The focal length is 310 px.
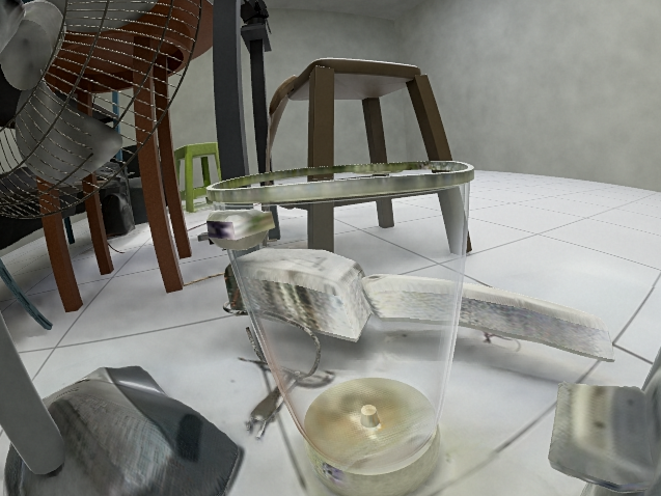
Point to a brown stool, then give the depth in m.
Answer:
(349, 78), 0.578 m

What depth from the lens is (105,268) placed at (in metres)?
0.791

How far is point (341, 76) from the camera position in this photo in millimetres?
558

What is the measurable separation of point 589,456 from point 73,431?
1.090 ft

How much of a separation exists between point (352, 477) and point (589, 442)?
0.155 meters

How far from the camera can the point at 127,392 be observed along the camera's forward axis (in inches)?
9.50

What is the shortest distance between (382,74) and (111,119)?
170.8 cm

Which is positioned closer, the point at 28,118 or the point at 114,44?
the point at 28,118

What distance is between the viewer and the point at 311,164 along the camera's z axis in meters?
0.542

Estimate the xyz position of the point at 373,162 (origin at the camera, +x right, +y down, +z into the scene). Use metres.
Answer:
(0.130, -0.264, 0.912)

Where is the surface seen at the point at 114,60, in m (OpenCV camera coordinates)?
(-0.642, -0.540, 0.622)

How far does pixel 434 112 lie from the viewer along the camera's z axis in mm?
613

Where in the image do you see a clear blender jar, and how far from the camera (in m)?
[388,254], 0.110 m

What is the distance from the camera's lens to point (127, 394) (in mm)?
236

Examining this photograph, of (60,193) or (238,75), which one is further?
(60,193)

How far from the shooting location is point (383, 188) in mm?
100

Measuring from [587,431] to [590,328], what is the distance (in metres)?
0.196

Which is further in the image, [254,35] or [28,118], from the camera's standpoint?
[254,35]

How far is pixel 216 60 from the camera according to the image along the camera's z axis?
1.388ft
